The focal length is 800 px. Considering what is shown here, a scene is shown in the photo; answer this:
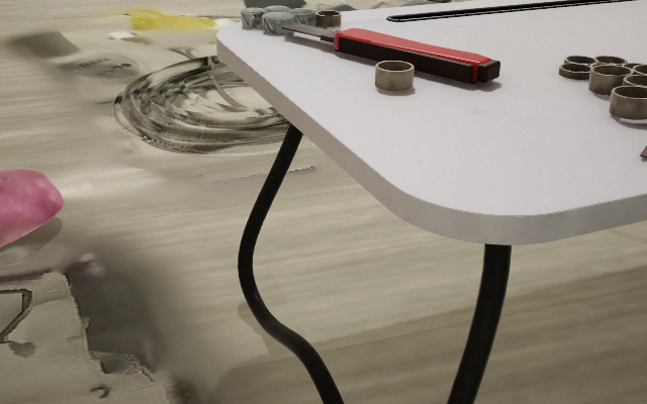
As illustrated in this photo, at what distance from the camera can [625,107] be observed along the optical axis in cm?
47.5

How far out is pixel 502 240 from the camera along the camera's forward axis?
0.37 m

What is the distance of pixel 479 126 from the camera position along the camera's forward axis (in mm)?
468

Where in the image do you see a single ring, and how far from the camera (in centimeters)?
[400, 79], 52.0 centimeters

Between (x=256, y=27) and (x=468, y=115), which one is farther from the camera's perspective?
(x=256, y=27)

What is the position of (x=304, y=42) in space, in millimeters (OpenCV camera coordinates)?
(-15, -125, 629)

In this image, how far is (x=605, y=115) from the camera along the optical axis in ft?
1.60

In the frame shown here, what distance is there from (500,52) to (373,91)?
0.465ft

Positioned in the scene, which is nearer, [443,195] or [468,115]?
[443,195]

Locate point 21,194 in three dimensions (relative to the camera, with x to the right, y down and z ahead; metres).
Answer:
(-0.323, -0.008, 0.855)

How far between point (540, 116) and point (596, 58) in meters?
0.13

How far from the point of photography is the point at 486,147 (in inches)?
17.29

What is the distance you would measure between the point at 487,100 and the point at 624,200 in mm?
147

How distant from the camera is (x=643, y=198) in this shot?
0.39 meters

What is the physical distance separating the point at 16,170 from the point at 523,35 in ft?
1.91

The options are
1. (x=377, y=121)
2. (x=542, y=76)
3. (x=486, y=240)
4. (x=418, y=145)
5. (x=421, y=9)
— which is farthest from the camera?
(x=421, y=9)

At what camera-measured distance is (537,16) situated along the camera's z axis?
71.7cm

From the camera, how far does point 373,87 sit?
53.2 centimetres
